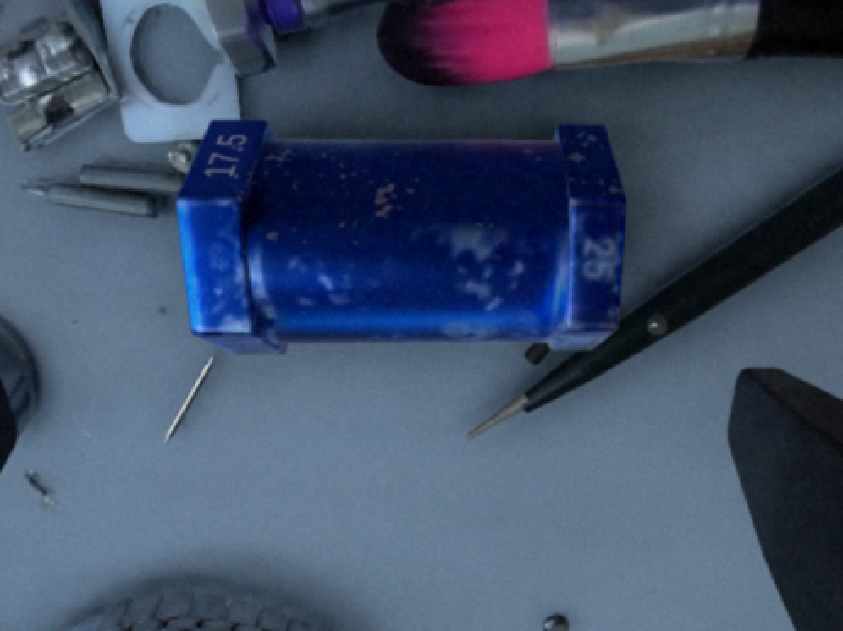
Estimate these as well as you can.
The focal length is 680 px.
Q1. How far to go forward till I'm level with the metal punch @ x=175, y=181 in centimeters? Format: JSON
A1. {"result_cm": 6.7}

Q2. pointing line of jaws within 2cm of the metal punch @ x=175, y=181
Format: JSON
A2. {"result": false}

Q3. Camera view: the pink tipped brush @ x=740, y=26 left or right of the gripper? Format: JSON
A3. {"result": "right"}

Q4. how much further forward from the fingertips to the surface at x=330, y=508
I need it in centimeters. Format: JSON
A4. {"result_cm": 6.0}

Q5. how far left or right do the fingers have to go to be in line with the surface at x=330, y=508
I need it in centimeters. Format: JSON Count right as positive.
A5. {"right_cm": -2.3}

